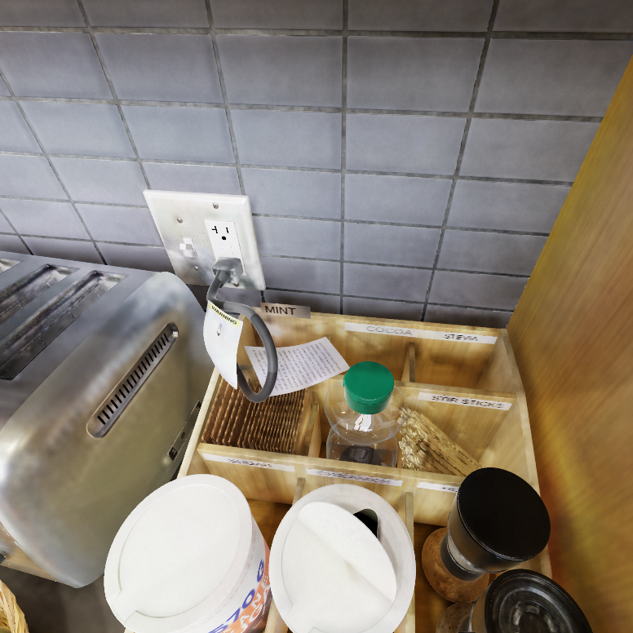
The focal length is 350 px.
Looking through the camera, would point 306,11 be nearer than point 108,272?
Yes

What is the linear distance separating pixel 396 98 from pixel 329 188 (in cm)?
8.9

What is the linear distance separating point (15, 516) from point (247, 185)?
311mm

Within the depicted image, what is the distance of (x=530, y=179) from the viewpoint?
29.3 cm

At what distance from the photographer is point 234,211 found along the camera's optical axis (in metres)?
0.363

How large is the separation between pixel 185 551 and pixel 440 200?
32.6cm

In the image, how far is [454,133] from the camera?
28.4 centimetres

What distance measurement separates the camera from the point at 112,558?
0.190 metres

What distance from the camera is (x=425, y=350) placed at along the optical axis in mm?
404

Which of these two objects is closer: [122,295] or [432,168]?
[432,168]

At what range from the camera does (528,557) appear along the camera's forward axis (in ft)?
0.652

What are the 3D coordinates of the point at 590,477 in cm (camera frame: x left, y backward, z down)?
(-18.2, -21.5, 10.7)

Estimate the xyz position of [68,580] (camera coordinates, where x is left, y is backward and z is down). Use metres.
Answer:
(0.201, -0.289, 0.217)

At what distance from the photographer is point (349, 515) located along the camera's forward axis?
0.168m

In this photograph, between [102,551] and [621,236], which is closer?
[621,236]

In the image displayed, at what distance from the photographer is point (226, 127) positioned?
320mm

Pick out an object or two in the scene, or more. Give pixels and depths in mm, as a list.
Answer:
- clear bottle (382, 410): 277 mm
- wall socket (215, 225): 376 mm
- pepper grinder (501, 526): 212 mm

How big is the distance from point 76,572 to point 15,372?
0.170m
